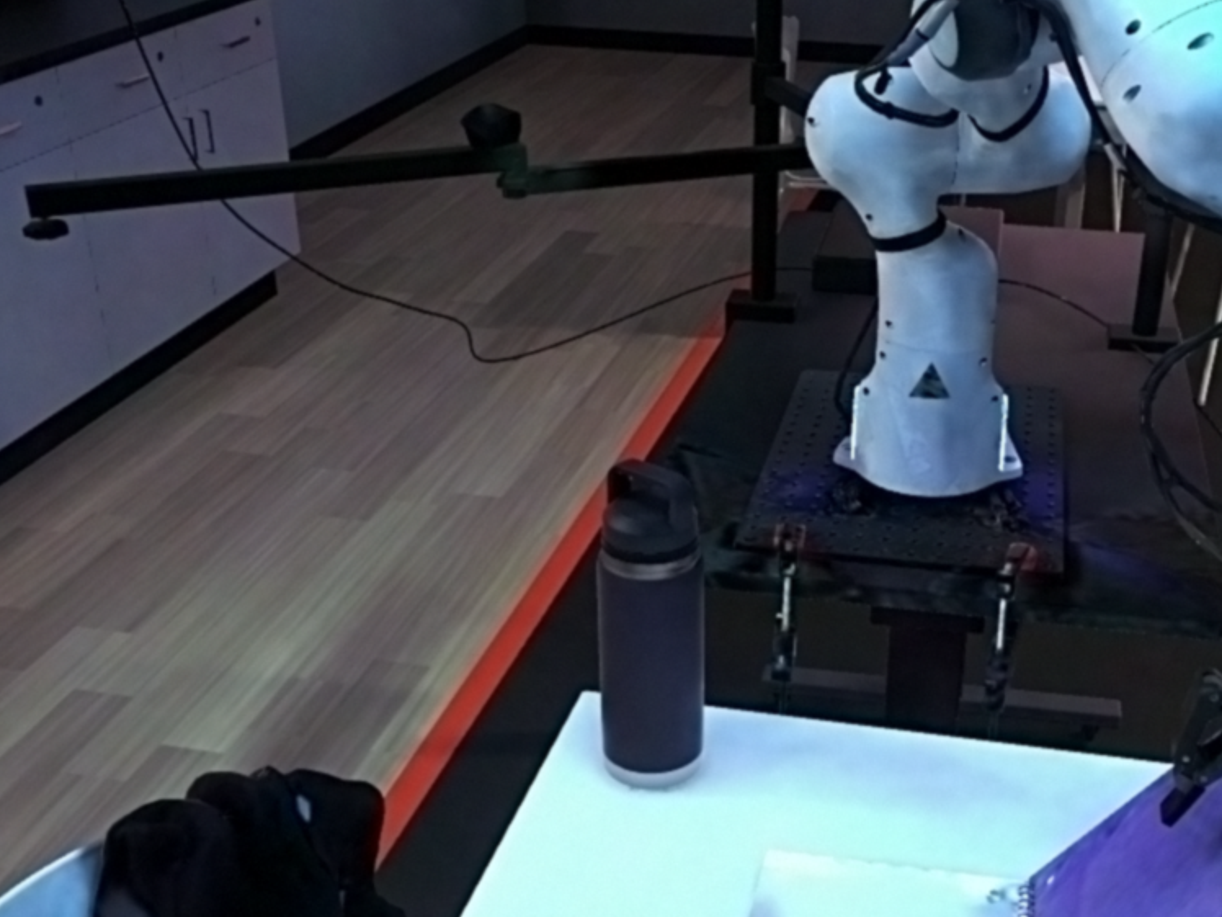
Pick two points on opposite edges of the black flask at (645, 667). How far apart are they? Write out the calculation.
True size ≈ 8.5 cm
Opposite edges: (599, 667), (703, 667)
Size in pixels = 703 - 599 = 104 px
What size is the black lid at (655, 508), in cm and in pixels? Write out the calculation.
True size ≈ 7.2 cm
Opposite edges: (607, 501), (697, 514)
Size in pixels = √((697 - 607)² + (514 - 501)²) = 91 px
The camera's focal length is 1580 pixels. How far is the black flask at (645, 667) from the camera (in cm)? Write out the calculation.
Depth = focal length · true size / size in pixels = 1580 · 8.5 / 104 = 129.1 cm
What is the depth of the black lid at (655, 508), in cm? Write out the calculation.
Depth = focal length · true size / size in pixels = 1580 · 7.2 / 91 = 125.0 cm
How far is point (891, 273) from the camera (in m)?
1.45
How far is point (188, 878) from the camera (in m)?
1.14
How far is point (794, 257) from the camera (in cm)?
228.7
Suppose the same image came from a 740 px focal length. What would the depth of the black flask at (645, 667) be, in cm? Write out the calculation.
Depth = focal length · true size / size in pixels = 740 · 8.5 / 104 = 60.5 cm
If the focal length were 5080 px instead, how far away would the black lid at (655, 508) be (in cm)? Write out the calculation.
Depth = focal length · true size / size in pixels = 5080 · 7.2 / 91 = 401.9 cm
